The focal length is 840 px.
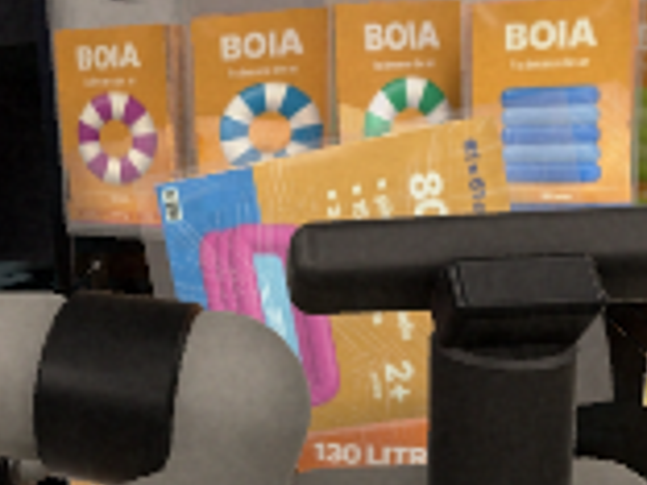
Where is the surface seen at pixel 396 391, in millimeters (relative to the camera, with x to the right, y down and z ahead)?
(55, 126, 750)

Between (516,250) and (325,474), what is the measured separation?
0.157 meters

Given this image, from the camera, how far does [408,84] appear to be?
0.895 m

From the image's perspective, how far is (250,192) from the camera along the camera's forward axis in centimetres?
70.7

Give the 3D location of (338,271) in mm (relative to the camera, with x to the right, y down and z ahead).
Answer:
(4, 12, 366)

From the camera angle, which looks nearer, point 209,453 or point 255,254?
point 209,453

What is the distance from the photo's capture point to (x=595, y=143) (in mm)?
899

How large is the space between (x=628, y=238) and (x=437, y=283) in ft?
0.264

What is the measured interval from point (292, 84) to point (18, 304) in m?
0.574

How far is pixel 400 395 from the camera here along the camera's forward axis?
752 mm

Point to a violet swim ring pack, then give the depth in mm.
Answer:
(134, 80), 955 mm

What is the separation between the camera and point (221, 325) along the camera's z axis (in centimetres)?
36.3

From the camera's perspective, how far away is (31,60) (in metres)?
1.209

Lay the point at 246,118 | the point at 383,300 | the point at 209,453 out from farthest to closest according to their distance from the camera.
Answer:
the point at 246,118 → the point at 383,300 → the point at 209,453

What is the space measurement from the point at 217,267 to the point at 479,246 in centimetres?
37.4

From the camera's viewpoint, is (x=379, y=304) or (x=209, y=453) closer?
(x=209, y=453)

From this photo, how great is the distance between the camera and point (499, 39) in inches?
34.82

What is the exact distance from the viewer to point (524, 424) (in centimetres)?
37.2
